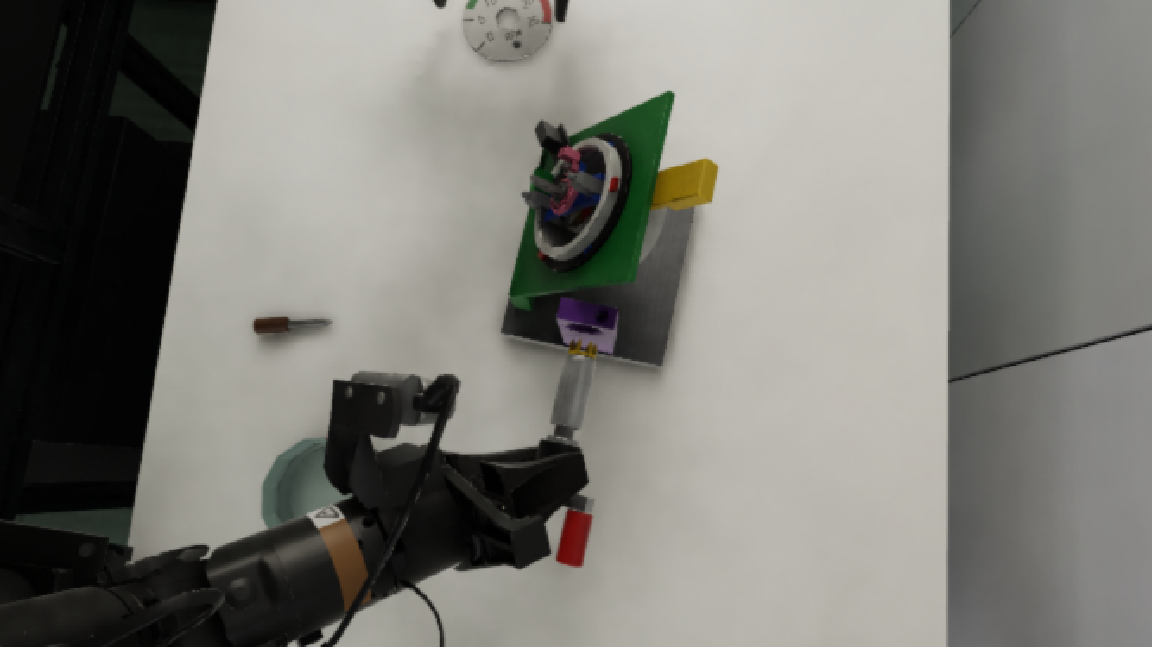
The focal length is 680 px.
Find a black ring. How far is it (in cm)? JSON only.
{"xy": [617, 214], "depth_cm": 40.1}
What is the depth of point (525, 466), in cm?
38.5
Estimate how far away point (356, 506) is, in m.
0.352
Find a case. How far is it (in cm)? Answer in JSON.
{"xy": [560, 237], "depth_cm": 46.6}
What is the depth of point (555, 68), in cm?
55.9
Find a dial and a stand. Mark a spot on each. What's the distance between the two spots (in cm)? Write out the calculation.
Dial: at (532, 35), depth ≈ 56.1 cm
Stand: at (546, 302), depth ≈ 51.8 cm
Difference across the image ≈ 22.6 cm
Depth difference = 56.1 − 51.8 = 4.3 cm
Distance = √(difference across the image² + depth difference²) = √(22.6² + 4.3²) = 23.0 cm
